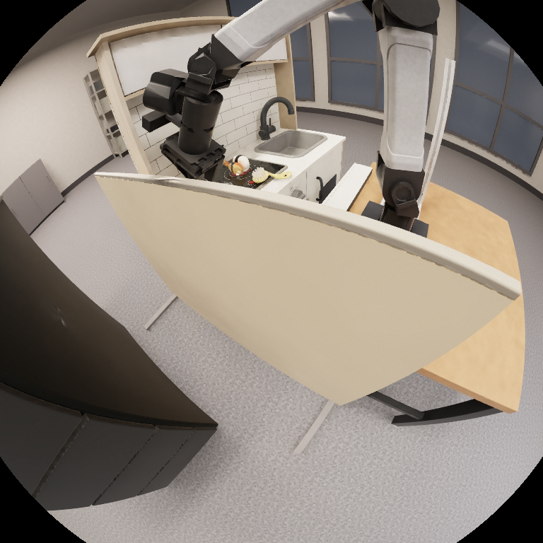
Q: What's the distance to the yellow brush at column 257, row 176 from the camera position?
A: 48.3 centimeters
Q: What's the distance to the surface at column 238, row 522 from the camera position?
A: 45.5 centimeters
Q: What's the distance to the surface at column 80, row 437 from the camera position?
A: 18.9 centimeters
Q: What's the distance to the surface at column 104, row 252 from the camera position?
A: 144.5 centimeters
